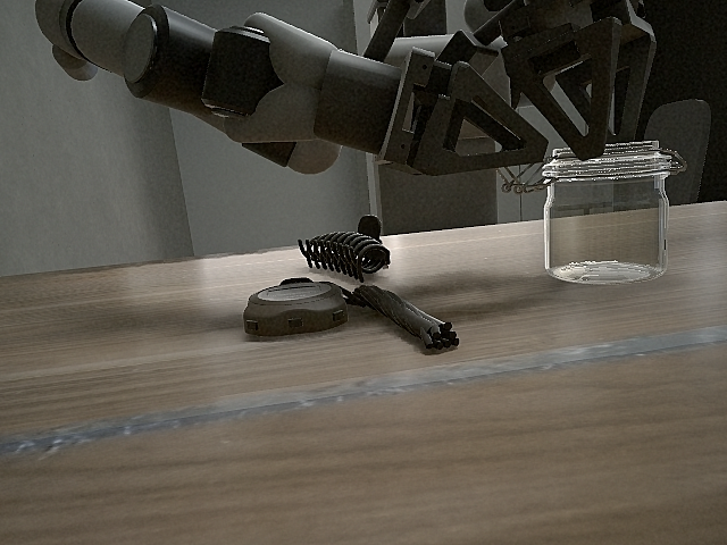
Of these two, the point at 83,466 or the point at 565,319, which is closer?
the point at 83,466

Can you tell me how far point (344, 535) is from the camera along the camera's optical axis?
133 mm

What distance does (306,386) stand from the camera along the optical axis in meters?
0.23

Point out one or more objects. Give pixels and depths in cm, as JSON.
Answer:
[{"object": "handheld digital stopwatch", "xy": [265, 310], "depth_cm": 30.1}, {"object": "clear jar", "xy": [615, 223], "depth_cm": 33.9}]

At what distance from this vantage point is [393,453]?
0.17 meters

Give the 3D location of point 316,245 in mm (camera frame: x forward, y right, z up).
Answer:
(484, -43, 24)

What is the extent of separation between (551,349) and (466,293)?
0.12 m

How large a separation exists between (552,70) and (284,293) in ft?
0.71

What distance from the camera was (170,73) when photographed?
0.36 metres

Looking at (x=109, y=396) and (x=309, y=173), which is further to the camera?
(x=309, y=173)

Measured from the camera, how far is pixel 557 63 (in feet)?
1.09

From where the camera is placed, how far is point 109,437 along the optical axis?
0.20 m

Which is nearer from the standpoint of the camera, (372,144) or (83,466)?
(83,466)

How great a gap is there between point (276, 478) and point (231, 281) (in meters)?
0.34

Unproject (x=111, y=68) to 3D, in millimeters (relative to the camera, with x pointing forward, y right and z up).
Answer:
(435, -204, 165)

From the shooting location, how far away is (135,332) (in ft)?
1.11

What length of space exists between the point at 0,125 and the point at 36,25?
0.44m

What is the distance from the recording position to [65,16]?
1.515 ft
